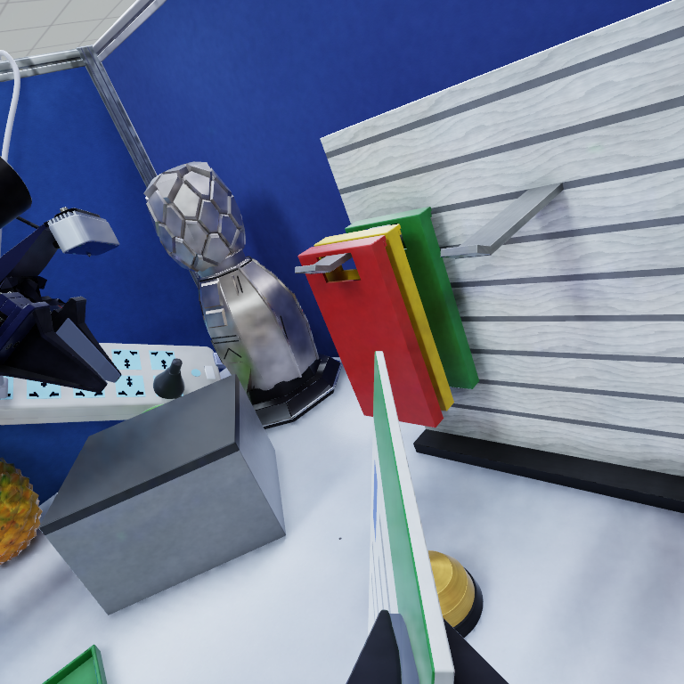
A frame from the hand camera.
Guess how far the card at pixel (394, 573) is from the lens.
90 mm
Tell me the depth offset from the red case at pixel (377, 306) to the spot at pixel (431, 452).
119 mm
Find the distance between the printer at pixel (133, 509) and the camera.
367 mm
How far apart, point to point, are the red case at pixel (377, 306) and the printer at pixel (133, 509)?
232 mm
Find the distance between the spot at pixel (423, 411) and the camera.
326 mm
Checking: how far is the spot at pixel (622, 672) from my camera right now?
237 mm
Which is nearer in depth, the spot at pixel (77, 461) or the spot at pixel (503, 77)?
The spot at pixel (503, 77)
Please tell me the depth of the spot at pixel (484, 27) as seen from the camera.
367 mm
